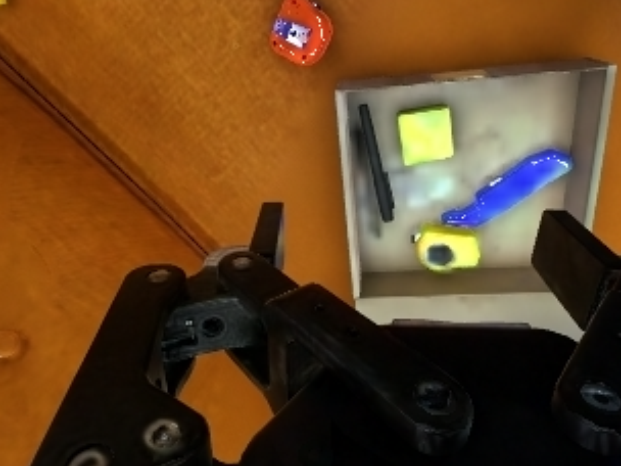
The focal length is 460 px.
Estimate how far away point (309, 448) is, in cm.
6.8
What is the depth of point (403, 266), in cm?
56.6
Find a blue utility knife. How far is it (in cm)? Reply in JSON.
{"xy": [523, 174], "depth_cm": 47.9}
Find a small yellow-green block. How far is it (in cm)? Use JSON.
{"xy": [432, 127], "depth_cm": 46.5}
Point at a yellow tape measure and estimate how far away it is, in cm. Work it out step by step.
Location: (440, 252)
Endpoints: (416, 246), (477, 246)
Span in pixels = 477 − 416 = 61 px
Actual span ≈ 6.7 cm
Distance = focal length × actual span ÷ span in pixels = 460 × 6.7 ÷ 61 = 50.5 cm
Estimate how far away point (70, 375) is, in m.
0.41
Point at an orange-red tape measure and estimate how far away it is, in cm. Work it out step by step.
Location: (299, 15)
Endpoints: (285, 56), (313, 0)
Span in pixels = √((313 − 285)² + (56 − 0)²) = 63 px
Actual span ≈ 5.7 cm
Distance = focal length × actual span ÷ span in pixels = 460 × 5.7 ÷ 63 = 41.6 cm
